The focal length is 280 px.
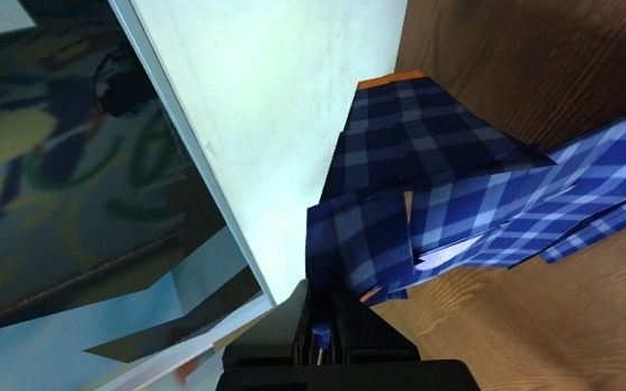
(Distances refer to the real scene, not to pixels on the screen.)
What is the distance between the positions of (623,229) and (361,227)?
1.158 ft

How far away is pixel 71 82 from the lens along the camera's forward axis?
330 mm

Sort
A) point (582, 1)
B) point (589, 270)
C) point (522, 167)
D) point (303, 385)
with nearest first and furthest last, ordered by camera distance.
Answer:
point (303, 385) → point (522, 167) → point (582, 1) → point (589, 270)

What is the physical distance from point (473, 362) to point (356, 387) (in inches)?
32.63

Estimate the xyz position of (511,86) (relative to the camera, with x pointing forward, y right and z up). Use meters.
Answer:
(0.348, 0.252, 0.138)

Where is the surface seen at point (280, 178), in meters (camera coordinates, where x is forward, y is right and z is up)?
(0.570, -0.062, 0.034)

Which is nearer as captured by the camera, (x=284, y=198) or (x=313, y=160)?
(x=313, y=160)

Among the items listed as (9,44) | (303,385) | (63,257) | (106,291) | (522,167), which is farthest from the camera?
(106,291)

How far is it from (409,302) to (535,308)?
1.506ft

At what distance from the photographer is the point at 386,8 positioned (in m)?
0.42

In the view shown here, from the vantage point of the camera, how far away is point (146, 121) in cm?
40.0

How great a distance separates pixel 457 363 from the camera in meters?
0.08

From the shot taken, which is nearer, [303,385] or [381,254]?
[303,385]

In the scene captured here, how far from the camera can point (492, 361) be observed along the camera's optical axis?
2.061 feet

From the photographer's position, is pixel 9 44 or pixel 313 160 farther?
pixel 313 160

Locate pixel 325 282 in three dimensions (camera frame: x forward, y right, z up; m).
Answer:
(0.147, 0.007, -0.045)

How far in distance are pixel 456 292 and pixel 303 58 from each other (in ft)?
1.94

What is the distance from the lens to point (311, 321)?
5.71 inches

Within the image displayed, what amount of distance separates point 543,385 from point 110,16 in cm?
87.4

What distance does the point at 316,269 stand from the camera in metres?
0.15

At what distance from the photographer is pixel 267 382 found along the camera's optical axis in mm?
76

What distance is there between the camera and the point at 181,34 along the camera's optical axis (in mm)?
318

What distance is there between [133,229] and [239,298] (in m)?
0.49
